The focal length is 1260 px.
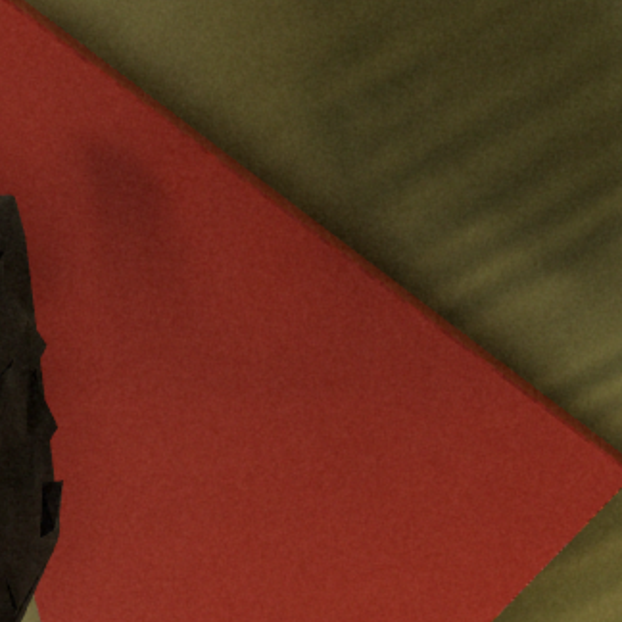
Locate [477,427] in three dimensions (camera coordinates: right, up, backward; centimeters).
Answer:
(1.5, -1.1, -11.6)

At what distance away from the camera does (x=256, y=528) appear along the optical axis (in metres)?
0.124

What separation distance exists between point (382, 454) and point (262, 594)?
0.065 feet

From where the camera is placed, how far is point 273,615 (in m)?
0.127

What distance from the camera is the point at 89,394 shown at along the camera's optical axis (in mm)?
121

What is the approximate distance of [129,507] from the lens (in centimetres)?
12.5

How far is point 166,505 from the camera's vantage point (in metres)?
0.124

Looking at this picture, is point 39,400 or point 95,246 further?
point 95,246

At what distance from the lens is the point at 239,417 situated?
0.392ft

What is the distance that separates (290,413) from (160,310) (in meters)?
0.015

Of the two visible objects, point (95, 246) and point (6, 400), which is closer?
point (6, 400)

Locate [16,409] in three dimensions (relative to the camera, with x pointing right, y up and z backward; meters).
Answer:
(-0.017, -0.006, -0.078)

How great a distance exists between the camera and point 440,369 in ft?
0.376

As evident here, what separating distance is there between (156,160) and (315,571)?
43 mm

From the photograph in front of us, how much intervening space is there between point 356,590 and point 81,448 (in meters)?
0.030

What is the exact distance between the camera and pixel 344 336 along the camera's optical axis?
0.115m

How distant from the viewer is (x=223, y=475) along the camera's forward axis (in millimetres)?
122

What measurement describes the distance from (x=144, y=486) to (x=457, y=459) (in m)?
0.030

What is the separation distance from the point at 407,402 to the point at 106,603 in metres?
0.038

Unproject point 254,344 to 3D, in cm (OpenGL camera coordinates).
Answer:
(-0.5, -0.3, -11.6)

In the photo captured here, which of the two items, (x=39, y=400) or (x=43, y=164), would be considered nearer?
(x=39, y=400)
